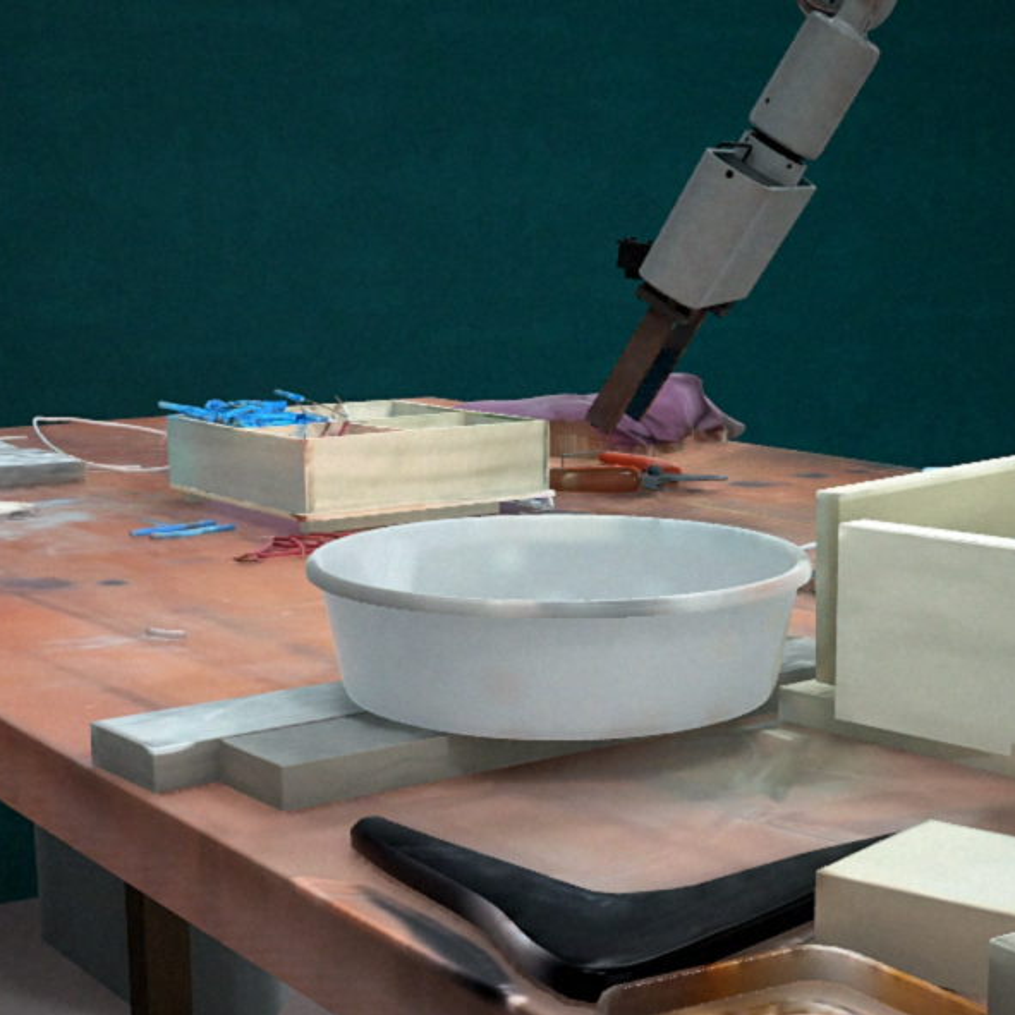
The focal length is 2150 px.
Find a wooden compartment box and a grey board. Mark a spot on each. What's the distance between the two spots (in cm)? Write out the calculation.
Wooden compartment box: pixel (409, 449), depth ≈ 132.8 cm
Grey board: pixel (148, 741), depth ≈ 75.5 cm
Offset in the image plane ≈ 17.1 cm
Depth offset = 132.8 - 75.5 = 57.3 cm
Total distance = sqrt(offset in the image plane^2 + depth offset^2) = sqrt(17.1^2 + 57.3^2) = 59.8 cm
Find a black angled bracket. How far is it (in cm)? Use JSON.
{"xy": [498, 902], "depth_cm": 60.4}
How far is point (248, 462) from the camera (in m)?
1.347
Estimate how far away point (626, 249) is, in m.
1.411
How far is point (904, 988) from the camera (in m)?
0.537
